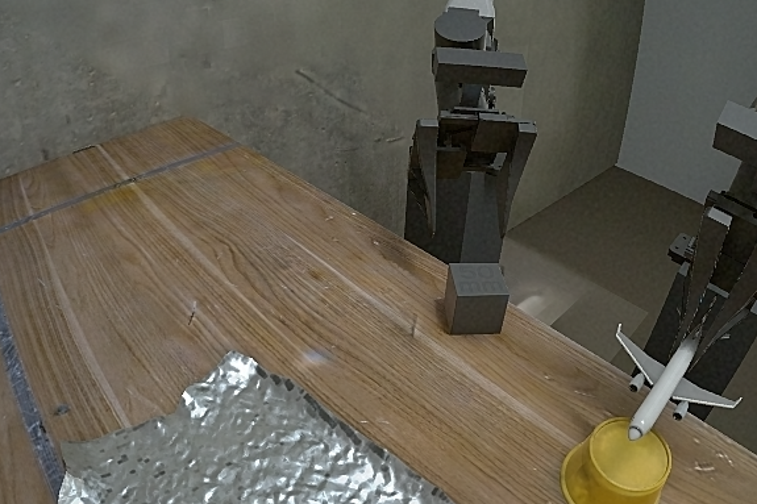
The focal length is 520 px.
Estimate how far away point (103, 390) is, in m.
0.43
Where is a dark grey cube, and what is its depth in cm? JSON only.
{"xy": [479, 303], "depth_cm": 48.6}
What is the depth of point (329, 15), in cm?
117.1
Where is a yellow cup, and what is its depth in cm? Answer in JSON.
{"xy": [616, 467], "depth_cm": 32.7}
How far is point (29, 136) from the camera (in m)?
0.82
